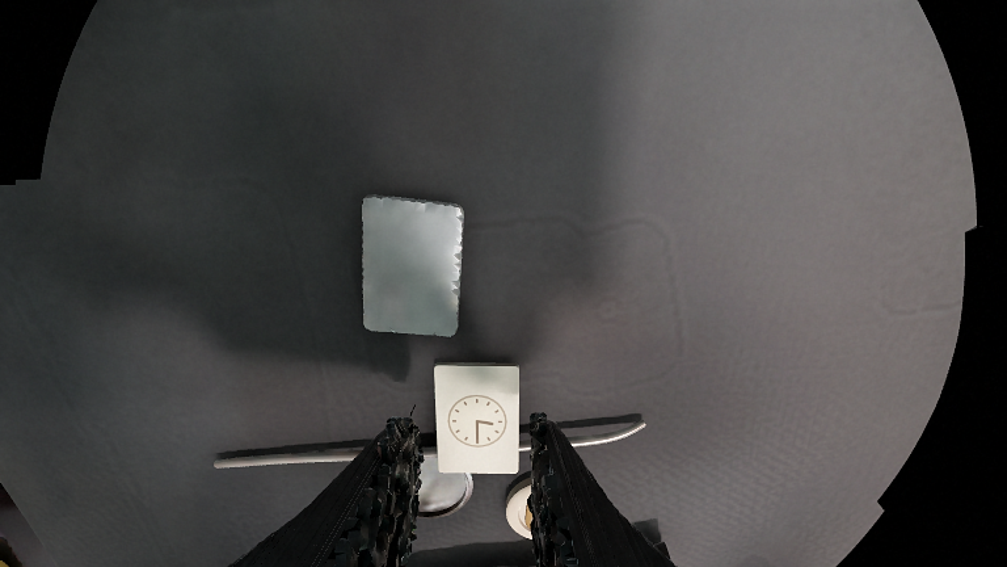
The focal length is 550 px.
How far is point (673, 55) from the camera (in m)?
0.095
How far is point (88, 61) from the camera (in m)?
0.094
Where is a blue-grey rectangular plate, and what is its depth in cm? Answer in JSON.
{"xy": [429, 294], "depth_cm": 11.3}
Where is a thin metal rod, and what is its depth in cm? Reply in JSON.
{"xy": [274, 460], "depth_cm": 13.2}
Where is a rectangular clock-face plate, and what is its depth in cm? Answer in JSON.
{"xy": [489, 414], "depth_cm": 12.4}
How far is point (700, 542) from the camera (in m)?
0.152
